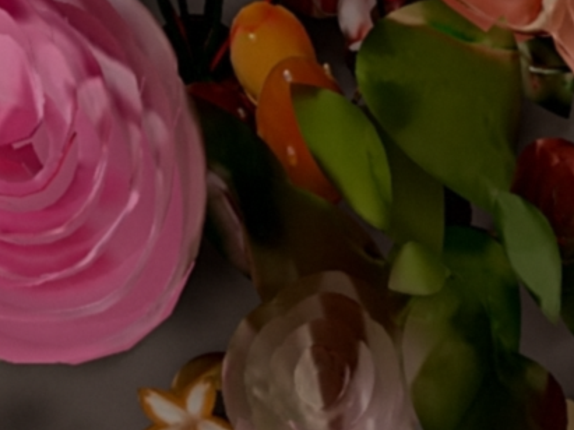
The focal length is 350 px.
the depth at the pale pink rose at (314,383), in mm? Its depth is about 176 mm.
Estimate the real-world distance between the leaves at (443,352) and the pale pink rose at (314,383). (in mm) The distance is about 66 mm.
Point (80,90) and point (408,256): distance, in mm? 129 mm or so.
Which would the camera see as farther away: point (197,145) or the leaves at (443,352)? The leaves at (443,352).
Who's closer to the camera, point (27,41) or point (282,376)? Point (27,41) is nearer the lens.
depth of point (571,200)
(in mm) It's about 153 mm away.
